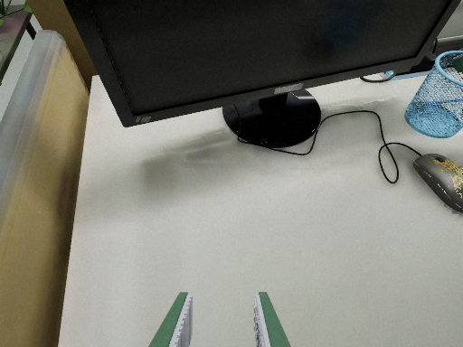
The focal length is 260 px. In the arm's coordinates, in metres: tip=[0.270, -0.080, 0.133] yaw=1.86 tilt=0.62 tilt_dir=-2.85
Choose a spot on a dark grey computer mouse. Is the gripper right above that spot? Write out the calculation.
Dark grey computer mouse: pixel (429, 172)
Going straight down, the gripper lands at: (227, 336)
Gap right in the image: about 0.336 m
Gap up in the image: about 0.232 m
Image right, in the arm's axes = (cos(yaw), sin(yaw)) = (cos(1.86), sin(1.86)) = (-0.285, 0.958)
Image up, in the arm's axes = (-sin(yaw), cos(yaw)) = (-0.958, -0.285)
Move = gap right * image right + gap up * image up = 0.336 * (-0.285, 0.958) + 0.232 * (-0.958, -0.285) = (-0.318, 0.256) m
Target = tip + move = (0.270, -0.080) + (-0.318, 0.256) = (-0.048, 0.176) m
Length of the move = sqrt((-0.318)^2 + 0.256^2) = 0.408 m
Lined up (within 0.02 m)? 0.408 >= 0.02, so no
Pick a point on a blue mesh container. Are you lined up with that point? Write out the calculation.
Blue mesh container: pixel (418, 126)
Going straight down, the gripper lands at: (227, 336)
Gap right in the image: about 0.305 m
Gap up in the image: about 0.283 m
Image right, in the arm's axes = (cos(yaw), sin(yaw)) = (cos(1.86), sin(1.86)) = (-0.285, 0.958)
Image up, in the arm's axes = (-sin(yaw), cos(yaw)) = (-0.958, -0.285)
Move = gap right * image right + gap up * image up = 0.305 * (-0.285, 0.958) + 0.283 * (-0.958, -0.285) = (-0.358, 0.212) m
Target = tip + move = (0.270, -0.080) + (-0.358, 0.212) = (-0.088, 0.132) m
Length of the move = sqrt((-0.358)^2 + 0.212^2) = 0.416 m
Lined up (within 0.02 m)? 0.416 >= 0.02, so no
